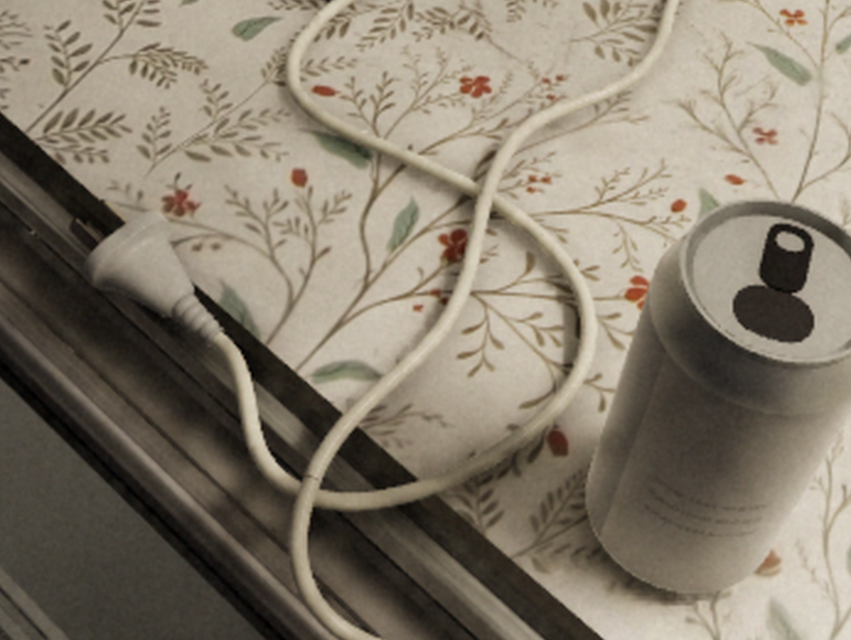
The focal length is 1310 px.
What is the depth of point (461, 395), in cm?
46.4
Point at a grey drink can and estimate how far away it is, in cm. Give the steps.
Pixel: (731, 402)
Endpoints: (629, 345), (831, 446)
Size in the image = sqrt((831 - 629)^2 + (446 - 345)^2) = 226 px
Physical size ≈ 6.3 cm
Depth = focal length * physical size / size in the image = 1310 * 6.3 / 226 = 36.5 cm
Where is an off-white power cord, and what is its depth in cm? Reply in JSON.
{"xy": [143, 252], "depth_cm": 46.1}
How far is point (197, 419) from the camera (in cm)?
49.0
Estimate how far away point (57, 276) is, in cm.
51.9
